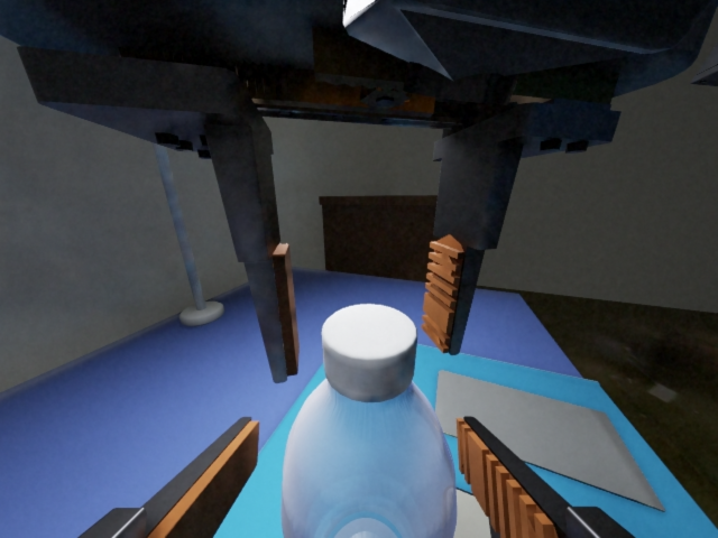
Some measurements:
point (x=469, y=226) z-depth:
64 mm.
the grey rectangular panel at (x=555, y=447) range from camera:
178 mm.
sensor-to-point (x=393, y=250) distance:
802 mm.
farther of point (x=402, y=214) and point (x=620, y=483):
Point (x=402, y=214).
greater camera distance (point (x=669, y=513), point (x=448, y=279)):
Point (x=669, y=513).
